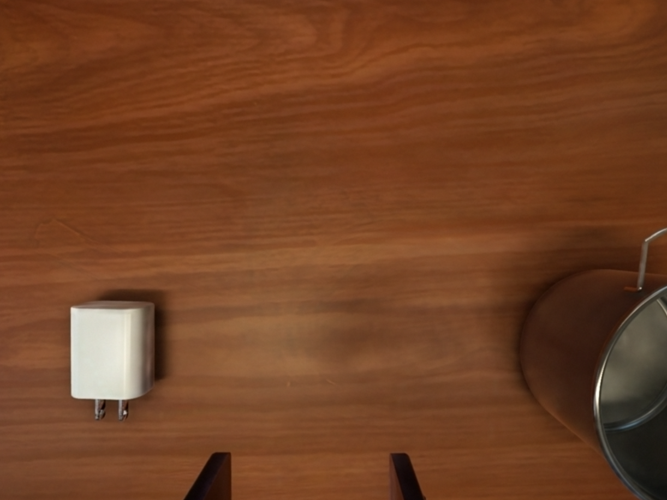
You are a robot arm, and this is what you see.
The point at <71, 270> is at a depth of 211 millimetres.
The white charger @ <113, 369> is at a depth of 188 millimetres.
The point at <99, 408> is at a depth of 196 millimetres.
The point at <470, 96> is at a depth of 204 millimetres.
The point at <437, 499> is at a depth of 211 millimetres.
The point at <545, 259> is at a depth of 206 millimetres.
